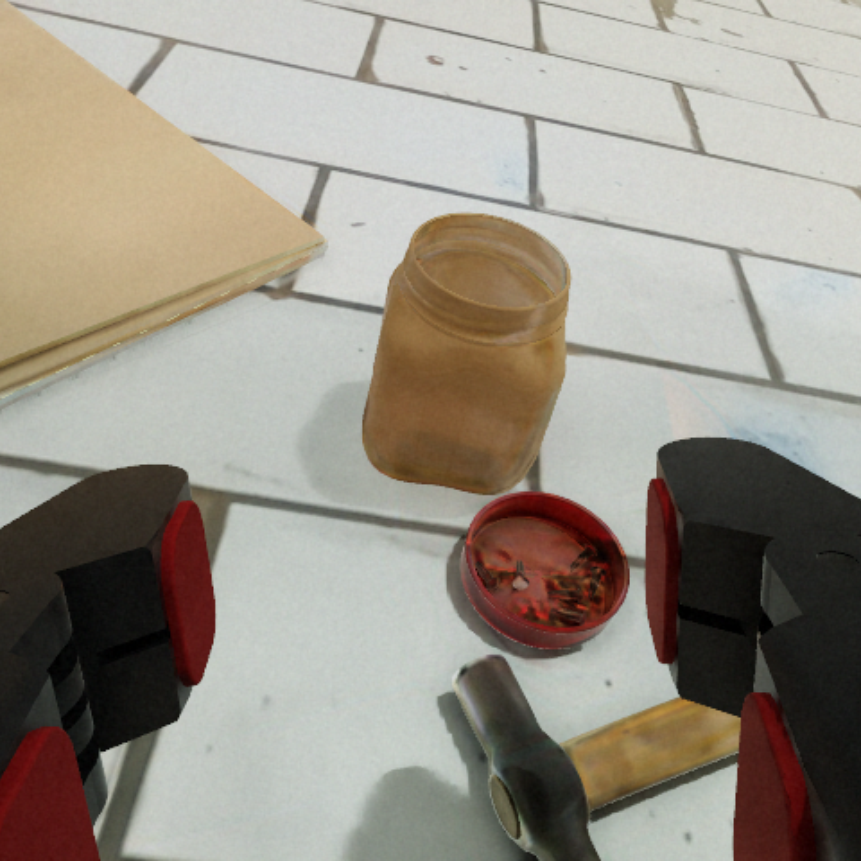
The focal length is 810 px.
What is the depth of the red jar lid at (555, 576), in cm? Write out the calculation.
Actual span ≈ 6.3 cm
Opposite edges: (467, 532), (618, 608)
Apparent span = sqrt((618 - 467)^2 + (608 - 532)^2) = 169 px
Distance = focal length * actual span / apparent span = 810 * 6.3 / 169 = 30.2 cm
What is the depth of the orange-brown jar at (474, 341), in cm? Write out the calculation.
Actual span ≈ 10.9 cm
Opposite edges: (446, 487), (498, 217)
Apparent span = sqrt((498 - 446)^2 + (487 - 217)^2) = 275 px
Distance = focal length * actual span / apparent span = 810 * 10.9 / 275 = 32.1 cm
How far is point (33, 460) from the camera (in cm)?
30.8
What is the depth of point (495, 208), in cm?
50.3
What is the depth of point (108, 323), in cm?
35.1
